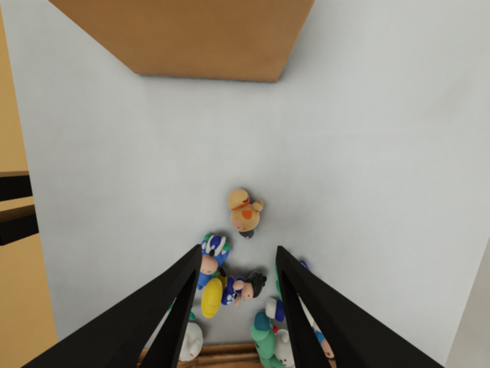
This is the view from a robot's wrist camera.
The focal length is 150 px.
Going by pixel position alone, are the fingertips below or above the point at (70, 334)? Above
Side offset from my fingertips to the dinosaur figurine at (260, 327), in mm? Right by 25 millimeters
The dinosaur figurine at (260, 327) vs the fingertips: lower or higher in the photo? Lower
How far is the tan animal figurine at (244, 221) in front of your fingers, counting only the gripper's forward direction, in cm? Around 5.0 centimeters
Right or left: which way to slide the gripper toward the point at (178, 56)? Left
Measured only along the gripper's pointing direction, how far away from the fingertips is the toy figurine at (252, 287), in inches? Around 1.6 inches
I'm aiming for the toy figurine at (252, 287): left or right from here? Right
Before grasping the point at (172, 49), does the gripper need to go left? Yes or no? Yes
